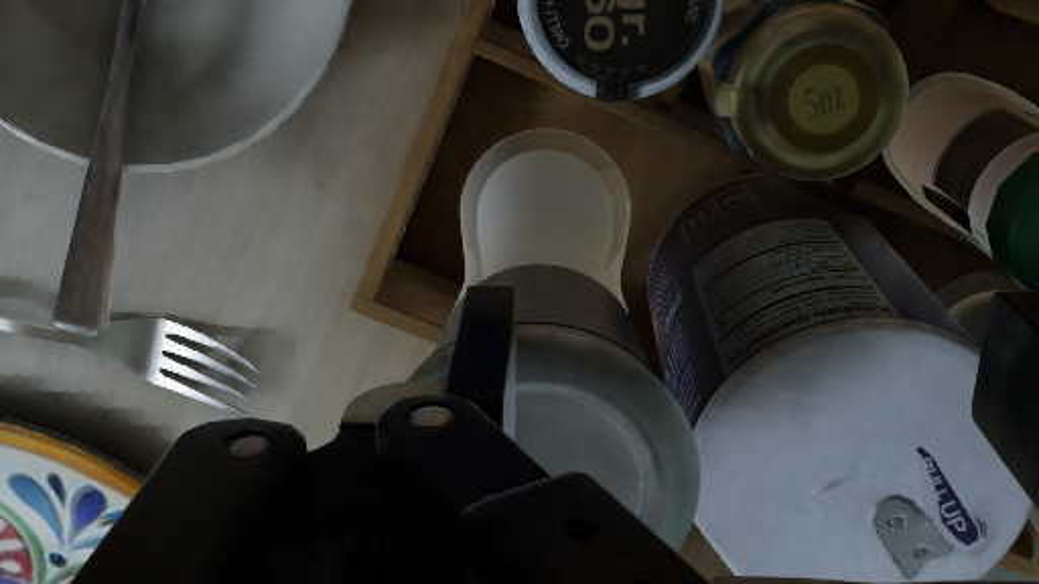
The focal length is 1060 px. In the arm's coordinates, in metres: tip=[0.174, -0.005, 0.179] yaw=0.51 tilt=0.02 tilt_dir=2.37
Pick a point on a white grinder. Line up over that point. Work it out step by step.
White grinder: pixel (502, 213)
Spot straight below the gripper: (642, 82)
Gap right in the image ~ -0.044 m
Gap up in the image ~ -0.026 m
Image right, in the arm's axes = (cos(yaw), sin(yaw)) = (cos(0.51), sin(0.51)) = (0.873, 0.488)
Image up, in the arm's axes = (-sin(yaw), cos(yaw)) = (-0.488, 0.873)
Move = gap right * image right + gap up * image up = -0.044 * (0.873, 0.488) + (-0.026) * (-0.488, 0.873) = (-0.026, -0.044) m
Target = tip + move = (0.174, -0.005) + (-0.026, -0.044) = (0.148, -0.049) m
Length of the move = sqrt((-0.026)**2 + (-0.044)**2) = 0.051 m
Lined up before the move (within 0.02 m)? 0.051 >= 0.02, so no
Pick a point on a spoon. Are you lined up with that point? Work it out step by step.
Spoon: pixel (92, 315)
Spot straight below the gripper: (642, 82)
Gap right in the image ~ -0.173 m
Gap up in the image ~ -0.062 m
Image right, in the arm's axes = (cos(yaw), sin(yaw)) = (cos(0.51), sin(0.51)) = (0.873, 0.488)
Image up, in the arm's axes = (-sin(yaw), cos(yaw)) = (-0.488, 0.873)
Move = gap right * image right + gap up * image up = -0.173 * (0.873, 0.488) + (-0.062) * (-0.488, 0.873) = (-0.121, -0.139) m
Target = tip + move = (0.174, -0.005) + (-0.121, -0.139) = (0.053, -0.144) m
Length of the move = sqrt((-0.121)**2 + (-0.139)**2) = 0.184 m
Lined up (within 0.02 m)? 0.184 >= 0.02, so no
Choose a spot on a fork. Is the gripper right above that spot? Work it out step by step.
Fork: pixel (120, 339)
Spot straight below the gripper: (642, 82)
Gap right in the image ~ -0.197 m
Gap up in the image ~ -0.102 m
Image right, in the arm's axes = (cos(yaw), sin(yaw)) = (cos(0.51), sin(0.51)) = (0.873, 0.488)
Image up, in the arm's axes = (-sin(yaw), cos(yaw)) = (-0.488, 0.873)
Move = gap right * image right + gap up * image up = -0.197 * (0.873, 0.488) + (-0.102) * (-0.488, 0.873) = (-0.122, -0.185) m
Target = tip + move = (0.174, -0.005) + (-0.122, -0.185) = (0.052, -0.190) m
Length of the move = sqrt((-0.122)**2 + (-0.185)**2) = 0.222 m
Lined up (within 0.02 m)? 0.222 >= 0.02, so no
